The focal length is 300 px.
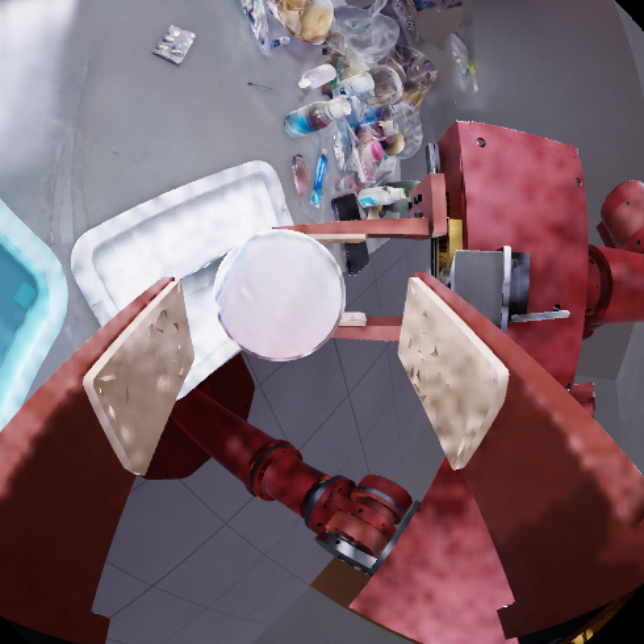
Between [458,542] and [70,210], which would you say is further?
[458,542]

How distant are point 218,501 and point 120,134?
5.250 feet

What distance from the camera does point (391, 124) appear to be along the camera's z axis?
20.78 inches

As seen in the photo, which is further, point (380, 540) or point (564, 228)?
point (380, 540)

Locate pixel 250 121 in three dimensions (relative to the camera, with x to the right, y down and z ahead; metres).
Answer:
(-0.105, -0.301, 0.372)

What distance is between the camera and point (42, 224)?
197mm

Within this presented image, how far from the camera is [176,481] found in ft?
3.66

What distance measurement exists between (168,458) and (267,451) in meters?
0.55

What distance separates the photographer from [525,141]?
0.316ft

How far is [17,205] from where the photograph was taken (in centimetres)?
16.9

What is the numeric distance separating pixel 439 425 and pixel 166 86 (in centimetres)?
44.0

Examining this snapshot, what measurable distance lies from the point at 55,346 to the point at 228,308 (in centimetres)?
30.0

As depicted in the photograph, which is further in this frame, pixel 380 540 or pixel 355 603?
pixel 380 540

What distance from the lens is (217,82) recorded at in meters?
0.31

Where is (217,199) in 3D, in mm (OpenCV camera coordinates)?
(-135, -159, 350)

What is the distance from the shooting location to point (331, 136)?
0.52 m

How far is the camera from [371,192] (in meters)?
0.58
